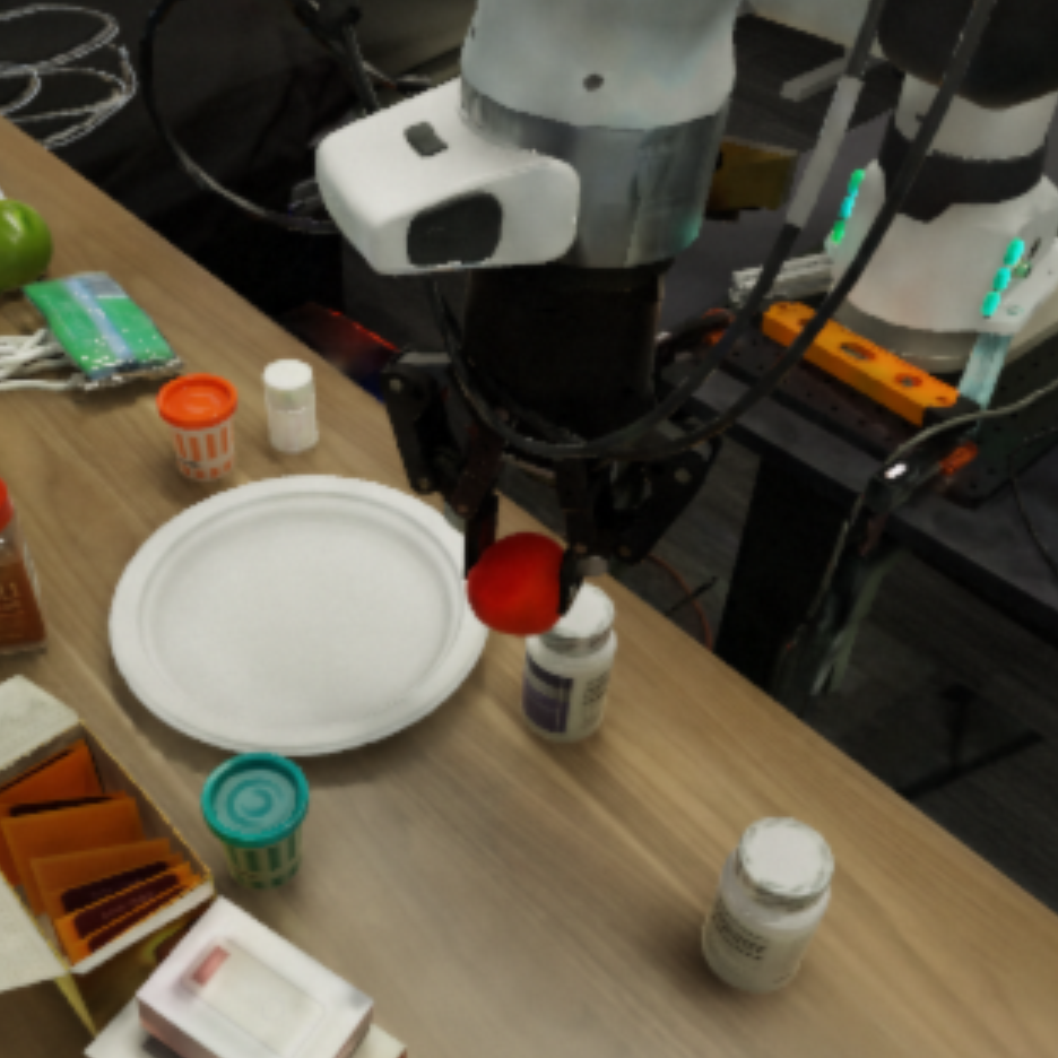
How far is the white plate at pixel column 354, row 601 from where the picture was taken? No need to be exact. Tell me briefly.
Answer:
75 centimetres or so.
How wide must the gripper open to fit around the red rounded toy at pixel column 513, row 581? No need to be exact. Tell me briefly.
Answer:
Somewhere near 4 centimetres.
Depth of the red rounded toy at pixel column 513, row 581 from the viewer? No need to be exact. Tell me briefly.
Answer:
Close to 53 centimetres.
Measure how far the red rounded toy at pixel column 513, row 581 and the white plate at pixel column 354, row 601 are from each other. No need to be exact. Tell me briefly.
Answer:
~23 centimetres
